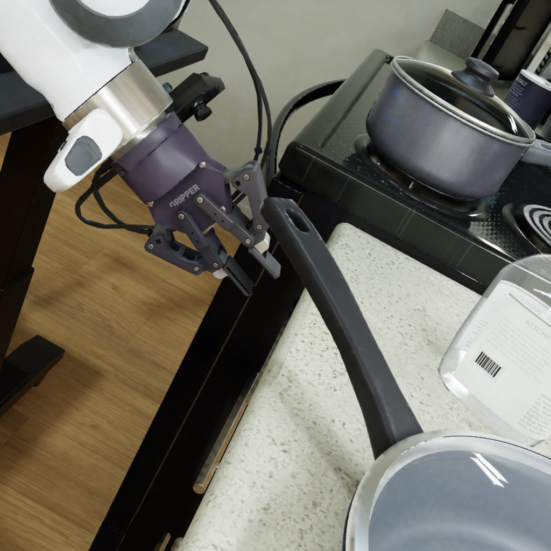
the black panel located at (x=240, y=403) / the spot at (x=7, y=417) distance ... 89 centimeters
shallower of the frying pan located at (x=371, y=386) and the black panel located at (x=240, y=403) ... the frying pan
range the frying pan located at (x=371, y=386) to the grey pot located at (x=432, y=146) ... 43 centimeters
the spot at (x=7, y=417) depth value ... 153 centimeters
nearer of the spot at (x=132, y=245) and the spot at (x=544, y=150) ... the spot at (x=544, y=150)
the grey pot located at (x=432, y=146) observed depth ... 83 centimeters
